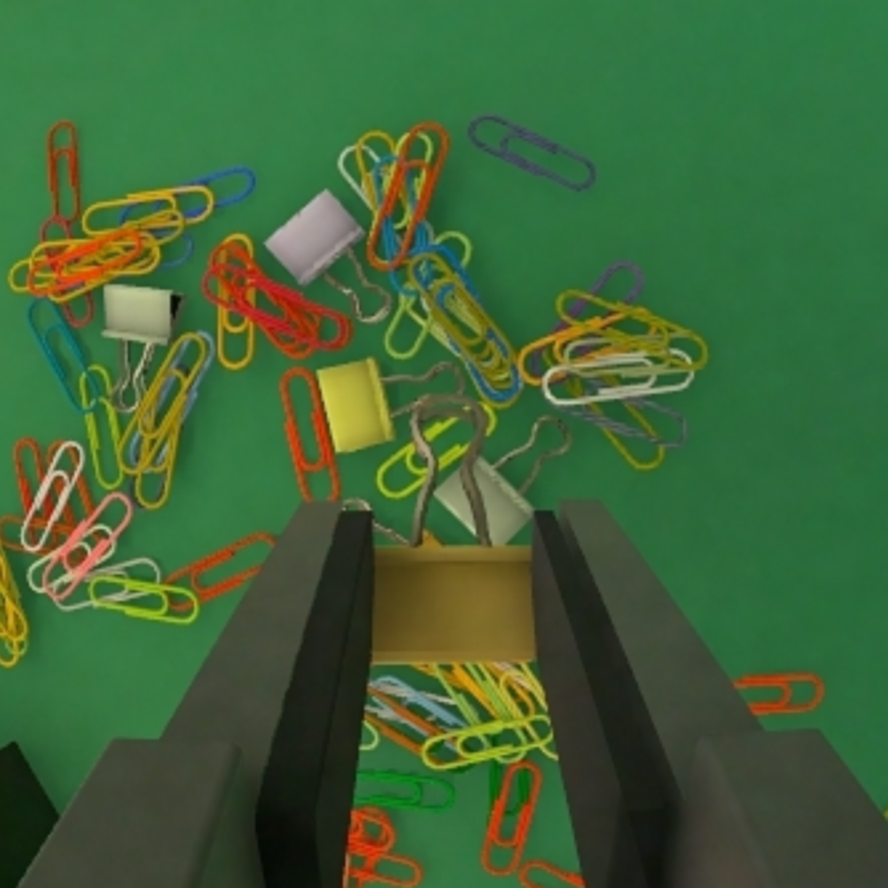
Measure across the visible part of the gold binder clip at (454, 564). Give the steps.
Actual span ≈ 2.7 cm
Endpoints: (454, 393), (454, 664)
Span in pixels = 664 − 393 = 271 px
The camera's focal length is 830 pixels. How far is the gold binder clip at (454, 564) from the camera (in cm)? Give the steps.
Distance from the camera = focal length × actual span / span in pixels = 830 × 2.7 / 271 = 8.3 cm
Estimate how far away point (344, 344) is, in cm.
16.2
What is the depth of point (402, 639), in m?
0.078
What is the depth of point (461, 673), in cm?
16.6
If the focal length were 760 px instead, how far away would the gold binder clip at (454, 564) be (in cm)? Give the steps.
Distance from the camera = focal length × actual span / span in pixels = 760 × 2.7 / 271 = 7.6 cm
